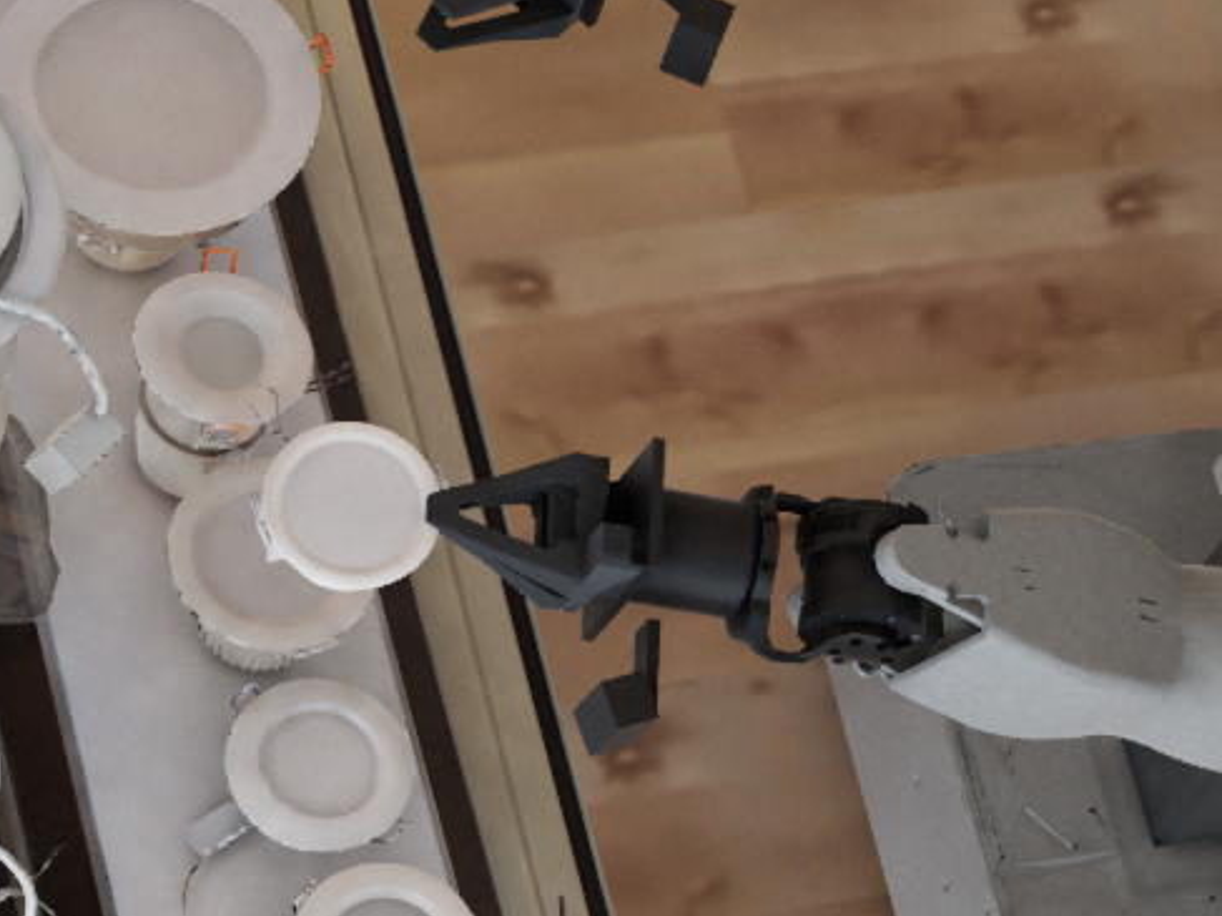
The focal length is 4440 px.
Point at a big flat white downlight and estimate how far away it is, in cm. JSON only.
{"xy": [217, 99], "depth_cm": 228.3}
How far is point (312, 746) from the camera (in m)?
2.201
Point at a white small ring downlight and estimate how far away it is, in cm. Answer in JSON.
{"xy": [196, 410], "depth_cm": 221.0}
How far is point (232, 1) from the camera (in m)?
2.308
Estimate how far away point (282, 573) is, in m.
2.221
